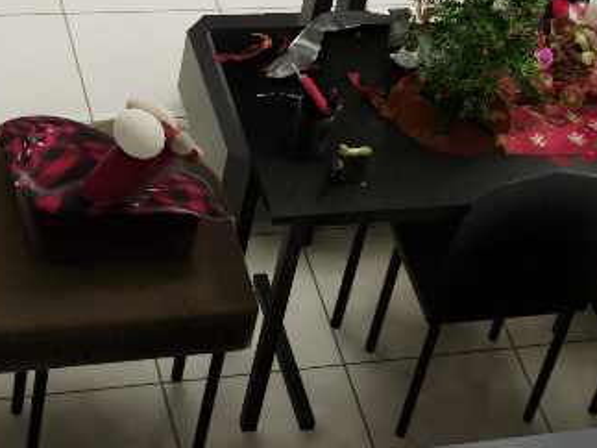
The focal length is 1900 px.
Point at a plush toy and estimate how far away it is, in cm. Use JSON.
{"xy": [132, 169], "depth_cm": 390.4}
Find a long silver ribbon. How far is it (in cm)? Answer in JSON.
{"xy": [305, 56], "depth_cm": 434.5}
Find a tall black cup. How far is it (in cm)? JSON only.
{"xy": [311, 134], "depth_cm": 410.6}
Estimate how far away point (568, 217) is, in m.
4.21
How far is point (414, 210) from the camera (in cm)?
411.3
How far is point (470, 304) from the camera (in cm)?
432.2
